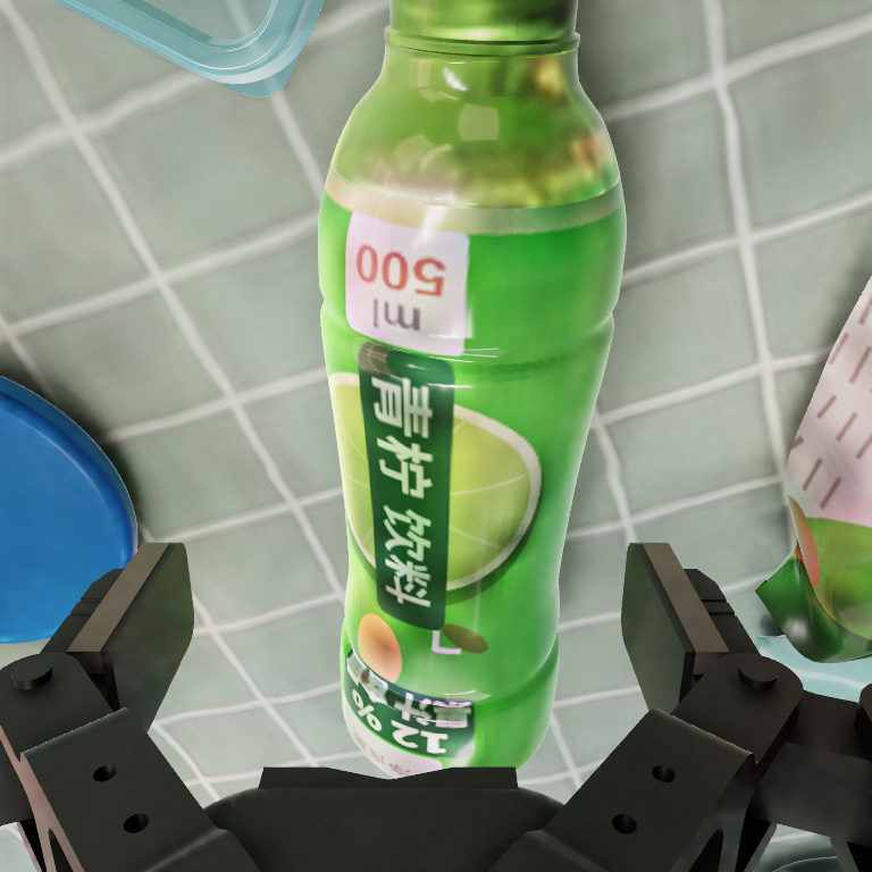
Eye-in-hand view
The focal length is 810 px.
Input: My fingers vs the spot at pixel column 672, row 114: how far apart, left to right? Use cm.
Output: right: 6.0 cm
Input: My fingers vs the spot at pixel column 70, row 344: how far apart, left to right? Use cm.
Output: left: 9.4 cm
Input: My fingers vs the spot at pixel column 86, row 337: how far apart, left to right? Use cm.
Output: left: 8.9 cm
Input: Along the approach direction, how far must the gripper still advance to reach the spot at pixel column 70, row 344? Use cm.
Output: 7.2 cm
Input: How much higher or lower than the tool line is the spot at pixel column 70, row 344, as seen by the wrist camera? Use cm.
Output: up: 2.8 cm
